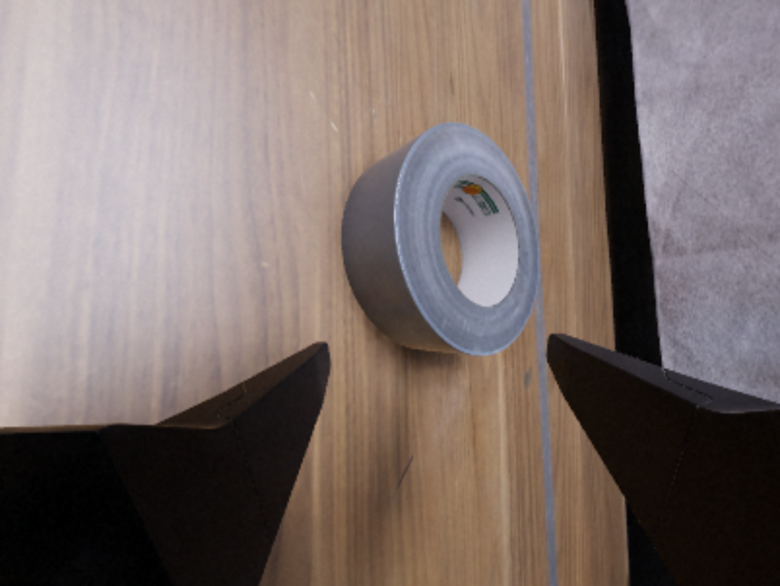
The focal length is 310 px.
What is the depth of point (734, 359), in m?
0.368
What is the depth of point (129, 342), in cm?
11.9
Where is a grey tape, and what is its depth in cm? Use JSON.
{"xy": [394, 260], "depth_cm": 14.6}
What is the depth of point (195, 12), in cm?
13.9
